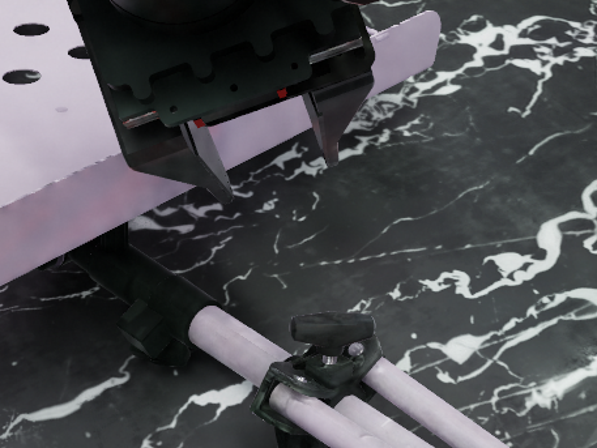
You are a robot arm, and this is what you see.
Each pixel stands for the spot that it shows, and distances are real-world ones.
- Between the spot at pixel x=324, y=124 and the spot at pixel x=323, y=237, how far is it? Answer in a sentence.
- The direct distance between the spot at pixel x=323, y=237 and the spot at pixel x=324, y=124 works out to 20.3 cm.
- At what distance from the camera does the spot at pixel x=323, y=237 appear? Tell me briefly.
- The spot at pixel x=323, y=237 sits 65.6 cm from the camera.
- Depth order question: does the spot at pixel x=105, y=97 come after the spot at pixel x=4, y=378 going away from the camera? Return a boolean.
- False
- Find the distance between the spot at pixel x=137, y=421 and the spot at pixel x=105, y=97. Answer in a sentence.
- From the spot at pixel x=137, y=421 to the spot at pixel x=105, y=97 it is 18.4 cm.
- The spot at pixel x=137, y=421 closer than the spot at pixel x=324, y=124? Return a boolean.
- False
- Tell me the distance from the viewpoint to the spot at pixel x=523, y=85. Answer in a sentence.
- In camera coordinates, the spot at pixel x=523, y=85 has a depth of 74.2 cm.
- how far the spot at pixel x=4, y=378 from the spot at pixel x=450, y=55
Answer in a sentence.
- Taking depth into account, the spot at pixel x=4, y=378 and the spot at pixel x=450, y=55 are 32.4 cm apart.
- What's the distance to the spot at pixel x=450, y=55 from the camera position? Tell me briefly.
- The depth of the spot at pixel x=450, y=55 is 76.4 cm.
